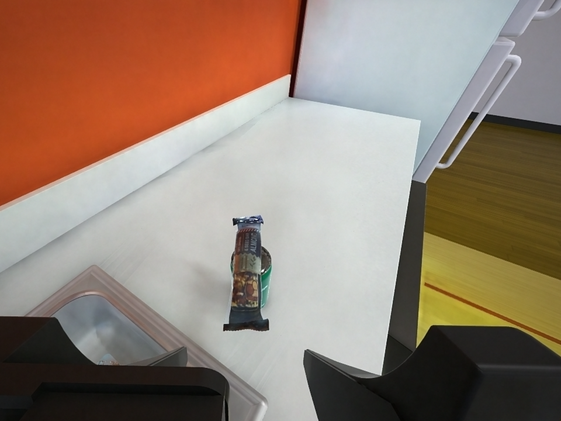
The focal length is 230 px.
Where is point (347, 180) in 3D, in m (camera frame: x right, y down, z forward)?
(0.167, -0.081, 0.654)

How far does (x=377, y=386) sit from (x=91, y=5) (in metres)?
0.605

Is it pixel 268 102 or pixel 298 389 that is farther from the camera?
pixel 268 102

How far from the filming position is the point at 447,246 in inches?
68.90

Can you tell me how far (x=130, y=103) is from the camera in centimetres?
45.7

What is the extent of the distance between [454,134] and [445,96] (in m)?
0.163

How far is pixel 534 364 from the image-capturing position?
4.9 centimetres

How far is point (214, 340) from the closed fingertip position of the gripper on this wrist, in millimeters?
208

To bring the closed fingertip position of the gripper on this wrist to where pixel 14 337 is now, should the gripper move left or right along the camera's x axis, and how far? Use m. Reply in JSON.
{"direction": "left", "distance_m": 0.028}

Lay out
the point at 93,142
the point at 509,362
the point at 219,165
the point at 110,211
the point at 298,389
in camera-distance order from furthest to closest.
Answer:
the point at 219,165, the point at 110,211, the point at 93,142, the point at 298,389, the point at 509,362

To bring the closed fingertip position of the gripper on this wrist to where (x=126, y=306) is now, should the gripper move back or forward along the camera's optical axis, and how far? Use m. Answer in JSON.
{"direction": "forward", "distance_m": 0.177}

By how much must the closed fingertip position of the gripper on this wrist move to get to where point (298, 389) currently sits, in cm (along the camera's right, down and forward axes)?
(4.2, 13.2, 14.7)

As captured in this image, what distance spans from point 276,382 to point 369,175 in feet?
1.845

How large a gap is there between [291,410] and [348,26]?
121.6 centimetres

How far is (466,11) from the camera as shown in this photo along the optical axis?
841 mm

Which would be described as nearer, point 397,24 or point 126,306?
point 126,306

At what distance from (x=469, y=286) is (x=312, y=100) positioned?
1.405 m

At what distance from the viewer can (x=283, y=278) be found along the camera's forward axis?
0.402m

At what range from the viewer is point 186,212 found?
49.0 cm

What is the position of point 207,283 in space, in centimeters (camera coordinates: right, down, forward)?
(-13.2, 12.6, 37.1)

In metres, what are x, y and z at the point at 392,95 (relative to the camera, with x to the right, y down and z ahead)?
(0.447, -0.487, 1.043)

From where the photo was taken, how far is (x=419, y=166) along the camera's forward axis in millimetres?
1172

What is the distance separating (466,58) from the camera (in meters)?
0.905

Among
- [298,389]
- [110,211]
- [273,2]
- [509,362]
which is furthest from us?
[273,2]

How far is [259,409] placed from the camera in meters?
0.264

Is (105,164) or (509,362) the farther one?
(105,164)

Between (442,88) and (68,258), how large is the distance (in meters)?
1.294
